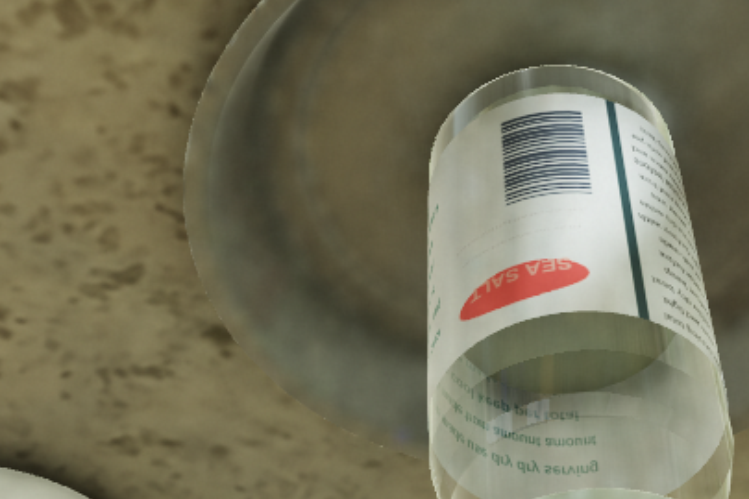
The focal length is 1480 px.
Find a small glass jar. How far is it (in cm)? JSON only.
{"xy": [527, 267], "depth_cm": 22.3}
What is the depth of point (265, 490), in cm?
35.5
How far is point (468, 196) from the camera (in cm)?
24.5
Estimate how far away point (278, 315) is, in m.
0.290
